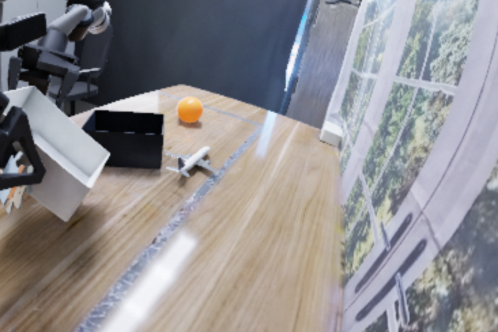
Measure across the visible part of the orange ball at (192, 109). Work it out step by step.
Real size ~ 7.2 cm
Edge pixels: (176, 109), (202, 109)
Size in the image = 202 - 176 = 26 px
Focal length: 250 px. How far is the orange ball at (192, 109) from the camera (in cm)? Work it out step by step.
Distance from the camera = focal length * real size / size in the image = 250 * 7.2 / 26 = 69.2 cm
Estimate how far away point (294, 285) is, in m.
0.315
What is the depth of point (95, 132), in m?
0.395
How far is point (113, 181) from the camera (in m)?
0.409
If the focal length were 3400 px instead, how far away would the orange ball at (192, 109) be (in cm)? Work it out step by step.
Distance from the camera = focal length * real size / size in the image = 3400 * 7.2 / 26 = 941.5 cm
